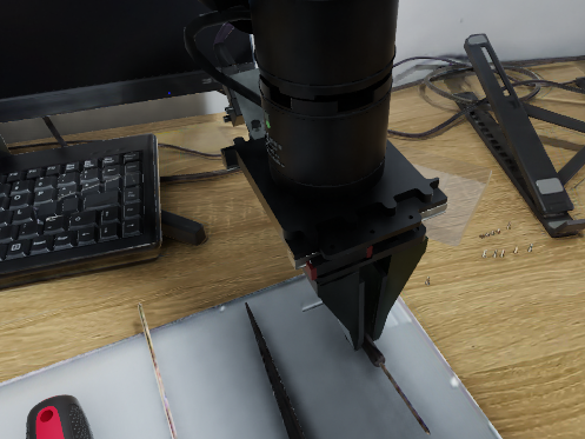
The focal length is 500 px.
What's the depth of the black laptop stand seen at (517, 126) in this frame? -> 441 millimetres.
Compute the depth of the surface at (469, 339) in camera coordinates. -> 330 millimetres.
Less than 200 millimetres from the camera: is that where the small black screwdriver seen at (372, 354) is? True or false? -> False.
Tell me which of the surface at (303, 137) and the black keyboard seen at (75, 200) is more distant from the lens. -> The black keyboard seen at (75, 200).
depth from camera for the surface at (397, 5) -> 183 millimetres.
In terms of depth, which comes first from the camera: the surface at (530, 160) or the surface at (366, 237)? -> The surface at (366, 237).
